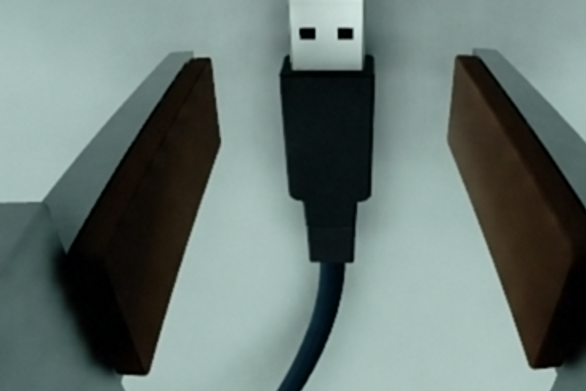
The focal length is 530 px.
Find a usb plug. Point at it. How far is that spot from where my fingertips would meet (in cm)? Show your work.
Where the fingertips would meet: pixel (333, 98), depth ~ 8.0 cm
Usb plug: pixel (335, 159), depth ~ 9.4 cm
Ahead = object depth - fingertip depth = 9.4 - 8.0 = 1.4 cm
Right of the fingertips ~ 0.0 cm
Down from the fingertips ~ 0.8 cm
Total distance = sqrt(ahead**2 + right**2 + down**2) = sqrt(1.4**2 + 0.0**2 + 0.8**2) = 1.6 cm
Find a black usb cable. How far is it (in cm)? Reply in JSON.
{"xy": [319, 330], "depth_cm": 12.6}
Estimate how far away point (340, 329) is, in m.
0.138
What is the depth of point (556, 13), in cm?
8.8
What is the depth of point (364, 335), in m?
0.140
